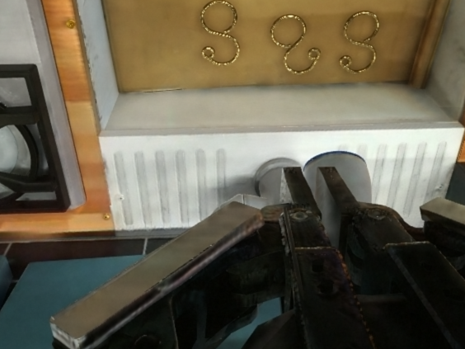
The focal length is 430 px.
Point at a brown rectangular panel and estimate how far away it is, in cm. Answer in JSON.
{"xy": [144, 28], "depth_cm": 42.3}
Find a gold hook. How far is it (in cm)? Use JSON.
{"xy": [203, 11], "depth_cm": 41.3}
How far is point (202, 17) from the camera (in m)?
0.417
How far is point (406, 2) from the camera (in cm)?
42.3
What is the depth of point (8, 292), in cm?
38.0
